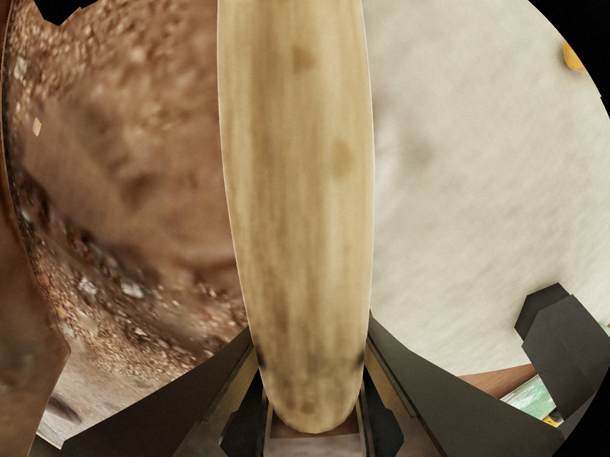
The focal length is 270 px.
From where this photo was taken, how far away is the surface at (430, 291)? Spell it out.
one hundred forty-seven millimetres
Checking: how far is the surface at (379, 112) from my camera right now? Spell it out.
one hundred one millimetres
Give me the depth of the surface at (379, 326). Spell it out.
eighty millimetres
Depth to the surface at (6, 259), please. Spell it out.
one hundred eleven millimetres
